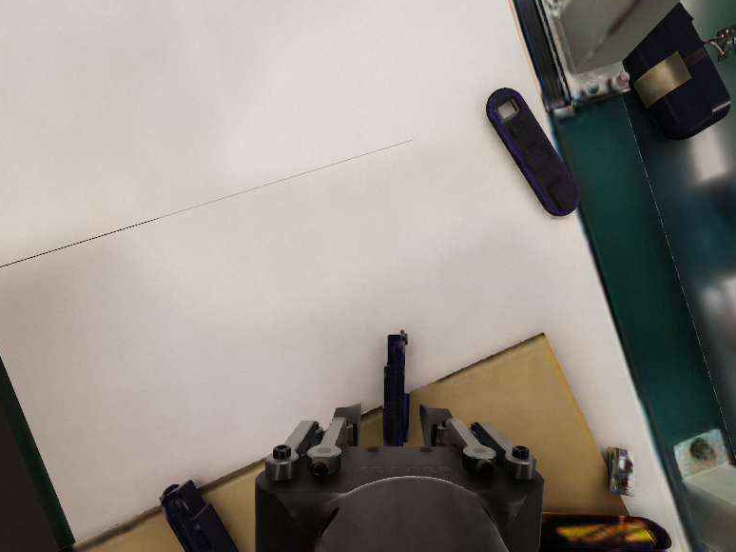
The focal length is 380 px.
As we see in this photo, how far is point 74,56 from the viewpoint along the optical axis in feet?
0.934

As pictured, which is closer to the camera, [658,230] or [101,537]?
[101,537]

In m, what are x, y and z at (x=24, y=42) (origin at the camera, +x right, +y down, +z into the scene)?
(-0.205, -0.133, 0.287)

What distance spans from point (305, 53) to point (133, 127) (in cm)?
11.9

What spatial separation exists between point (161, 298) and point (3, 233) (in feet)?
0.330

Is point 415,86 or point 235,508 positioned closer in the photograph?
point 235,508

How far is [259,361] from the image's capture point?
0.248 m

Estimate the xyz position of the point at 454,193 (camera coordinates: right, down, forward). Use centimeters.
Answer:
(6.3, -4.9, 26.3)

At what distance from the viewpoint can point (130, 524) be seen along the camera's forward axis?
22.9cm

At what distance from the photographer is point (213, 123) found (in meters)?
0.275

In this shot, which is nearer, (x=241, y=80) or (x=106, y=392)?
(x=106, y=392)

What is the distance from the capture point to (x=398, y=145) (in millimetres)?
269

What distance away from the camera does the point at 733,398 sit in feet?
0.850

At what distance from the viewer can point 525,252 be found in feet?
0.834

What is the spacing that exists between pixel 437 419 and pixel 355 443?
1.65 inches

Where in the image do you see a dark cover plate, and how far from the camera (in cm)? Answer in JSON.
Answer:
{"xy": [522, 139], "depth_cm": 26.2}

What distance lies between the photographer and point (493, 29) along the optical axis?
28.1 cm

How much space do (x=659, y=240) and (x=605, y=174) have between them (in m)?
0.061
